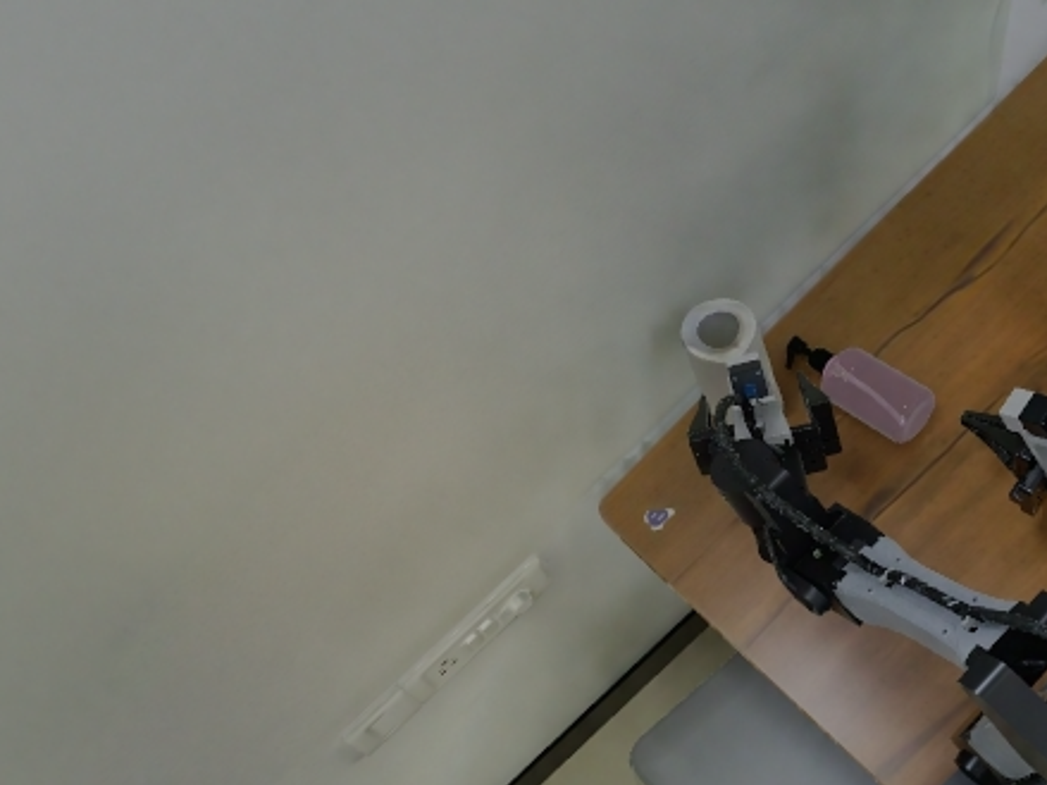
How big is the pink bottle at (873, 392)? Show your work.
Real span ≈ 11.7 cm
Edges: (827, 364), (925, 423)
Span in pixels = √((925 - 827)² + (423 - 364)²) = 114 px
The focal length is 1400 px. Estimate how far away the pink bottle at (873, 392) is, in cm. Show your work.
Depth = focal length · real span / span in pixels = 1400 · 11.7 / 114 = 143.7 cm
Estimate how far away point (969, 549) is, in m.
1.439
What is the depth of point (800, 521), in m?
1.138
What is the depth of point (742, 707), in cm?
170.9
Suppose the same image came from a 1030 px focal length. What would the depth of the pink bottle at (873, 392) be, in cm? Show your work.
Depth = focal length · real span / span in pixels = 1030 · 11.7 / 114 = 105.7 cm
